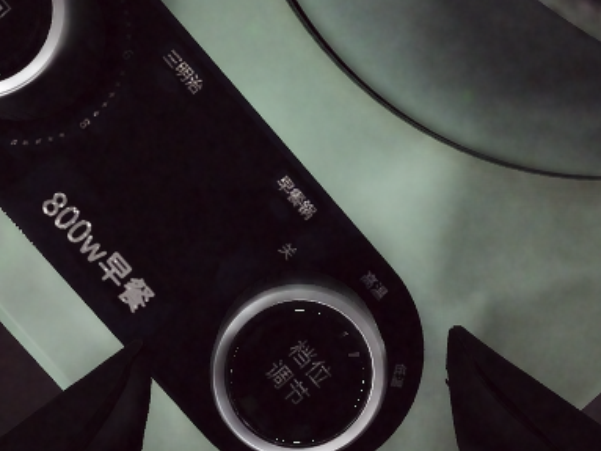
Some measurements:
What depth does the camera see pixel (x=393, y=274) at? Pixel (x=393, y=274) appears at a camera distance of 13.8 centimeters.
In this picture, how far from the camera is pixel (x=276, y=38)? Pixel (x=276, y=38) appears at a camera distance of 13.7 centimeters.
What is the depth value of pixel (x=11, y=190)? The depth of pixel (x=11, y=190) is 13.7 centimeters.
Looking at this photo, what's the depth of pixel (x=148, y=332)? The camera is separated from pixel (x=148, y=332) by 13.8 centimeters.
